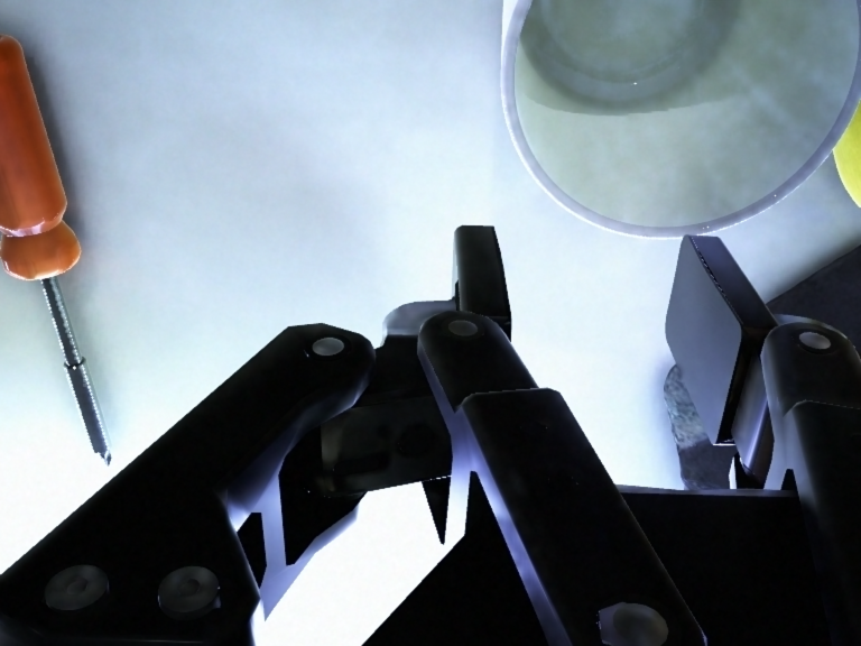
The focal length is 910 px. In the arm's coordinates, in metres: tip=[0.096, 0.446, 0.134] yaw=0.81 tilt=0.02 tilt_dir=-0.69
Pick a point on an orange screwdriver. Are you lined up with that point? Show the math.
Orange screwdriver: pixel (25, 166)
Spot straight below the gripper: (524, 80)
Offset right in the image ≈ -0.170 m
Offset up in the image ≈ -0.046 m
Image right, in the arm's axes = (cos(yaw), sin(yaw)) = (cos(0.81), sin(0.81)) = (0.689, 0.724)
Image up, in the arm's axes = (-sin(yaw), cos(yaw)) = (-0.724, 0.689)
Move = offset right × image right + offset up × image up = -0.170 × (0.689, 0.724) + (-0.046) × (-0.724, 0.689) = (-0.084, -0.155) m
Goal = tip + move = (0.096, 0.446) + (-0.084, -0.155) = (0.012, 0.291) m
Distance to move = √((-0.084)² + (-0.155)²) = 0.176 m
Lined up (within 0.02 m)? 0.176 ≥ 0.02, so no
